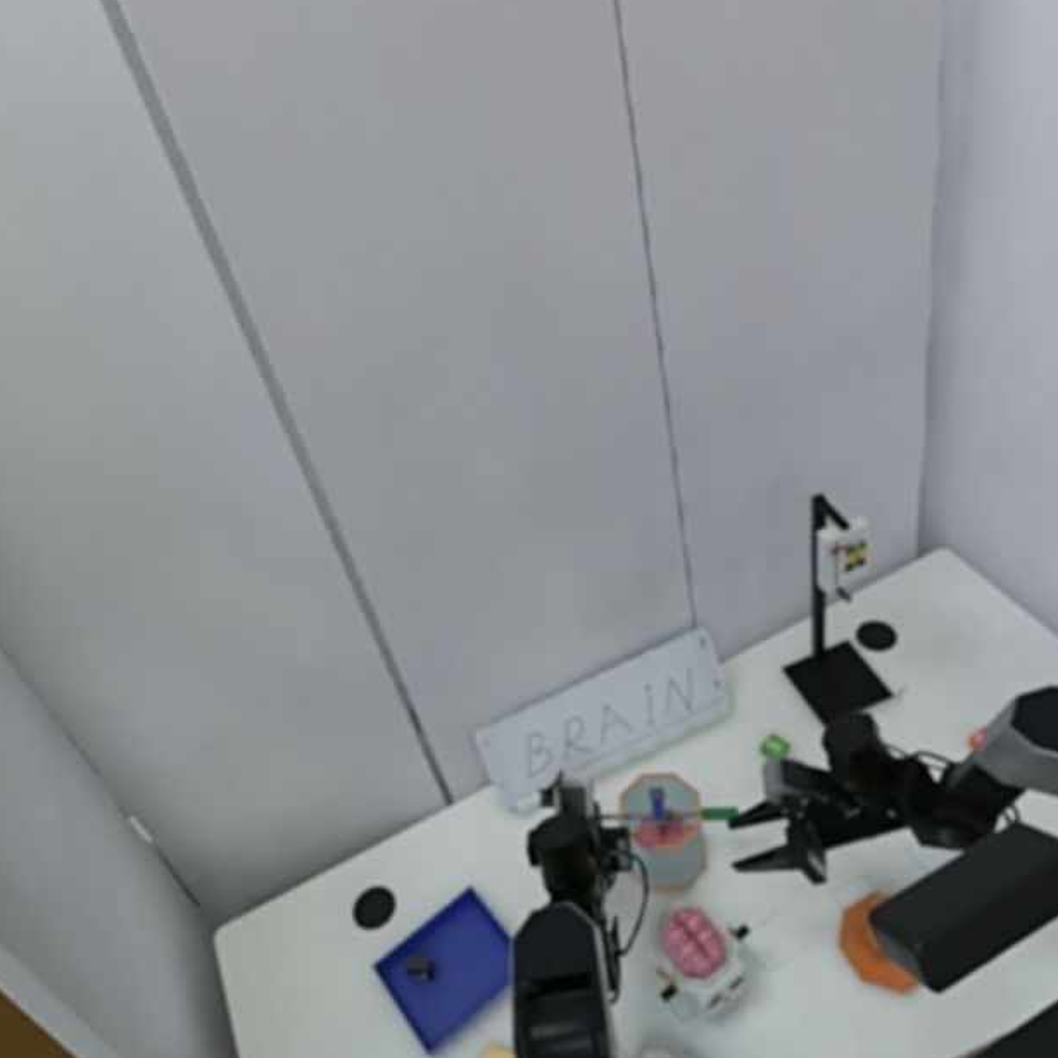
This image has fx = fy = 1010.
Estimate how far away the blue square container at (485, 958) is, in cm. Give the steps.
Physical span ~ 13.1 cm
Edge pixels: (416, 929), (483, 1012)
Span in the image = sqrt((483 - 416)**2 + (1012 - 929)**2) = 107 px
Distance from the camera = focal length * physical span / span in the image = 1010 * 13.1 / 107 = 123.7 cm
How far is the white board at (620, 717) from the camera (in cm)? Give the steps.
Physical span ~ 35.2 cm
Edge pixels: (490, 778), (720, 671)
Span in the image = sqrt((720 - 490)**2 + (778 - 671)**2) = 254 px
Distance from the camera = focal length * physical span / span in the image = 1010 * 35.2 / 254 = 140.0 cm
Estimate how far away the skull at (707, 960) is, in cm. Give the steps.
Physical span ~ 10.5 cm
Edge pixels: (650, 955), (747, 965)
Span in the image = sqrt((747 - 650)**2 + (965 - 955)**2) = 98 px
Distance from the camera = focal length * physical span / span in the image = 1010 * 10.5 / 98 = 108.2 cm
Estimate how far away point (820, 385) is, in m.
1.315
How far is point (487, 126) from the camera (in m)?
0.933
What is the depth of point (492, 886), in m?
1.295
